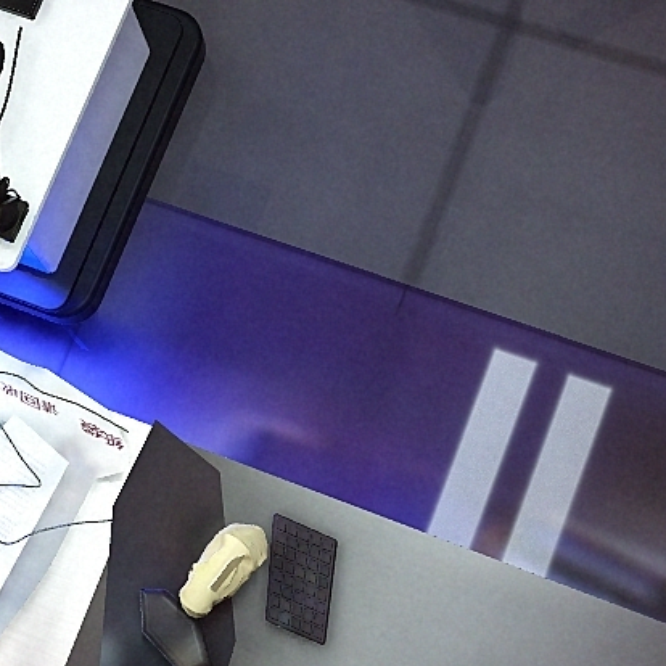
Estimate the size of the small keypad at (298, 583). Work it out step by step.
True span: about 15.3 cm
Opposite edges: (293, 632), (305, 526)
Span in pixels = sqrt((305 - 293)^2 + (632 - 526)^2) = 107 px
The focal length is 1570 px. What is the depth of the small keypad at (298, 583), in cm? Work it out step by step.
Depth = focal length * true span / span in pixels = 1570 * 15.3 / 107 = 224.5 cm
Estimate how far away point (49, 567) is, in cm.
230.0
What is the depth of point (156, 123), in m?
3.139
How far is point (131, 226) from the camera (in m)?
3.148
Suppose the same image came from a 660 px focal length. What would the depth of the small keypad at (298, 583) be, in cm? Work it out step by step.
Depth = focal length * true span / span in pixels = 660 * 15.3 / 107 = 94.4 cm
